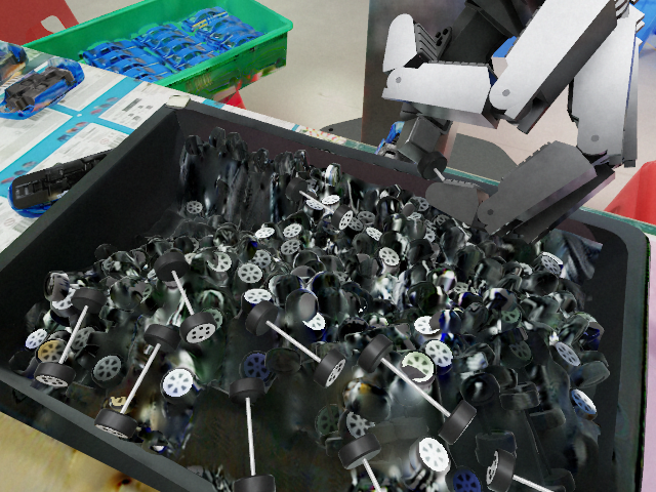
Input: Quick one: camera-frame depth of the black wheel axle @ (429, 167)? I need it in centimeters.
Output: 29.7 centimeters
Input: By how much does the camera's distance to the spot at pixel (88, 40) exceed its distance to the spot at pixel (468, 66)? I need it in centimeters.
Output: 88.4 centimeters
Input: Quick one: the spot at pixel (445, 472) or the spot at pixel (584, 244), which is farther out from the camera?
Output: The spot at pixel (584, 244)
